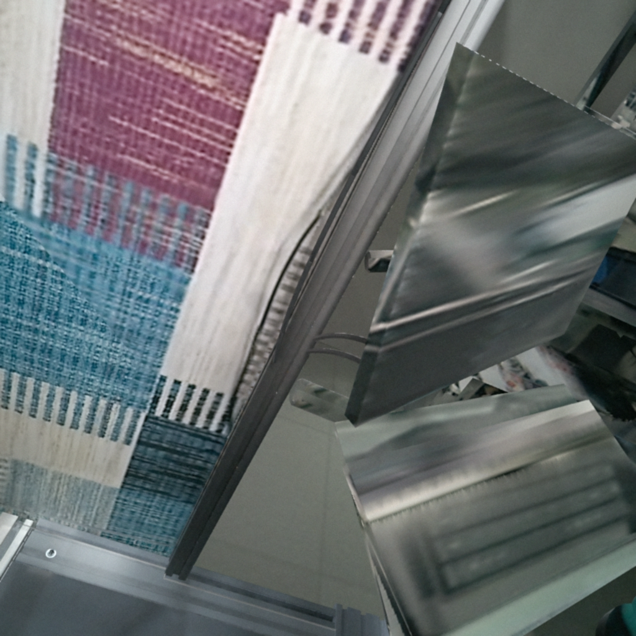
**Question:** Which is the more faraway one, the spot at (320, 333) or the spot at (193, 571)?
**Answer:** the spot at (193, 571)

**Question:** depth of the spot at (432, 56)
(in m)
**Answer:** approximately 0.332 meters

**Question:** Camera distance of the spot at (253, 450)? (in m)
**Answer:** approximately 0.545 meters

**Question:** What's farther from the viewpoint: the spot at (322, 253) or the spot at (10, 610)?
**Answer:** the spot at (10, 610)

**Question:** How far apart are the spot at (320, 333) and the spot at (253, 450) in real space, point to point? (in m)
**Answer:** approximately 0.168 meters

**Question:** Give the depth of the spot at (279, 607) relative to the camera. (in m)
**Answer:** approximately 0.719 meters

